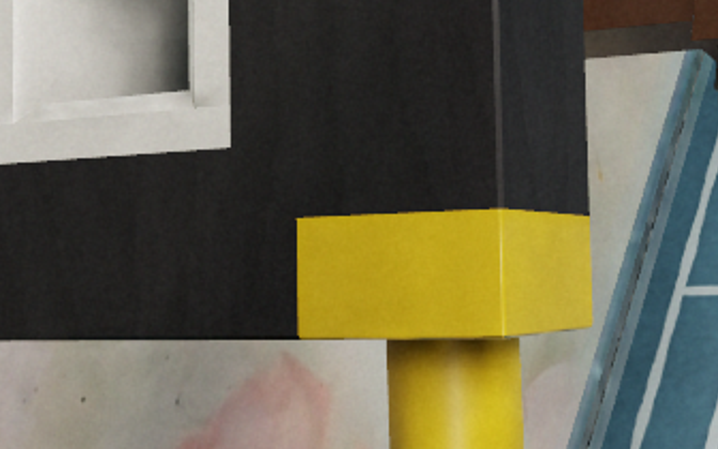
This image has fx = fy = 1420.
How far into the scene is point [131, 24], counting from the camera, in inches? about 4.6 inches
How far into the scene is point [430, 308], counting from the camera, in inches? about 3.5 inches
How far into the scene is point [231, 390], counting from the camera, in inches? about 18.1 inches
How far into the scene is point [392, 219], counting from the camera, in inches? about 3.6 inches
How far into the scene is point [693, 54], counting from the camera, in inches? about 29.9 inches
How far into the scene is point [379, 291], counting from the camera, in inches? about 3.6 inches
